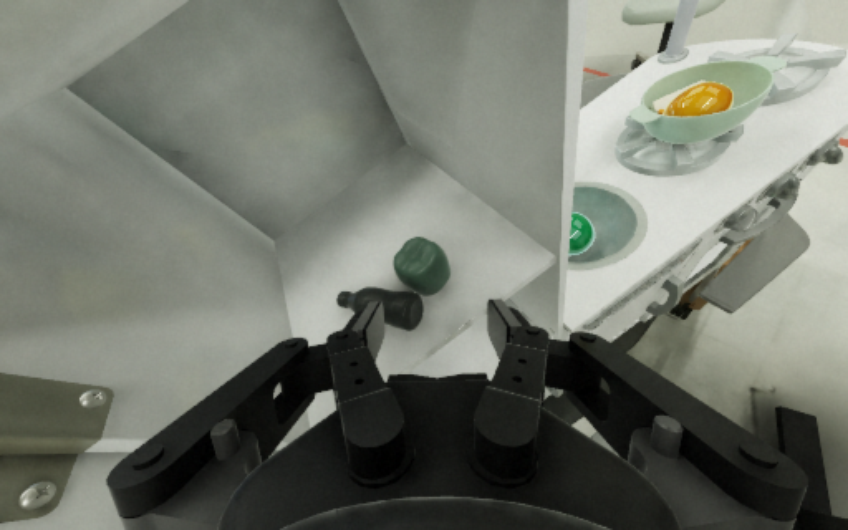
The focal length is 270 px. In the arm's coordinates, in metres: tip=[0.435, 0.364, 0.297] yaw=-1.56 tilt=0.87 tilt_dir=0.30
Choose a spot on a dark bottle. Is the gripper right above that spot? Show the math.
Dark bottle: at (406, 312)
Going straight down, the gripper lands at: (509, 400)
Error right in the image ≈ -0.035 m
Error up in the image ≈ 0.023 m
Image right, in the arm's axes = (cos(yaw), sin(yaw)) = (cos(-1.56), sin(-1.56)) = (0.011, -1.000)
Image up, in the arm's axes = (-sin(yaw), cos(yaw)) = (1.000, 0.011)
Move = error right × image right + error up × image up = -0.035 × (0.011, -1.000) + 0.023 × (1.000, 0.011) = (0.023, 0.035) m
New position = tip + move = (0.435, 0.364) + (0.023, 0.035) = (0.458, 0.399) m
Distance to move = √(0.023² + 0.035²) = 0.042 m
Lined up (within 0.02 m)? 0.042 ≥ 0.02, so no
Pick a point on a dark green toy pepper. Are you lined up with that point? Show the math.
Dark green toy pepper: at (413, 260)
Going straight down, the gripper lands at: (509, 400)
Error right in the image ≈ -0.026 m
Error up in the image ≈ 0.062 m
Image right, in the arm's axes = (cos(yaw), sin(yaw)) = (cos(-1.56), sin(-1.56)) = (0.011, -1.000)
Image up, in the arm's axes = (-sin(yaw), cos(yaw)) = (1.000, 0.011)
Move = error right × image right + error up × image up = -0.026 × (0.011, -1.000) + 0.062 × (1.000, 0.011) = (0.062, 0.027) m
New position = tip + move = (0.435, 0.364) + (0.062, 0.027) = (0.497, 0.391) m
Distance to move = √(0.062² + 0.027²) = 0.068 m
Lined up (within 0.02 m)? 0.068 ≥ 0.02, so no
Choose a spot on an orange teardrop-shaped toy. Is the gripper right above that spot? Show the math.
Orange teardrop-shaped toy: at (706, 95)
Going straight down, the gripper lands at: (509, 400)
Error right in the image ≈ 0.301 m
Error up in the image ≈ 0.280 m
Image right, in the arm's axes = (cos(yaw), sin(yaw)) = (cos(-1.56), sin(-1.56)) = (0.011, -1.000)
Image up, in the arm's axes = (-sin(yaw), cos(yaw)) = (1.000, 0.011)
Move = error right × image right + error up × image up = 0.301 × (0.011, -1.000) + 0.280 × (1.000, 0.011) = (0.283, -0.298) m
New position = tip + move = (0.435, 0.364) + (0.283, -0.298) = (0.718, 0.066) m
Distance to move = √(0.283² + (-0.298)²) = 0.411 m
Lined up (within 0.02 m)? 0.411 ≥ 0.02, so no
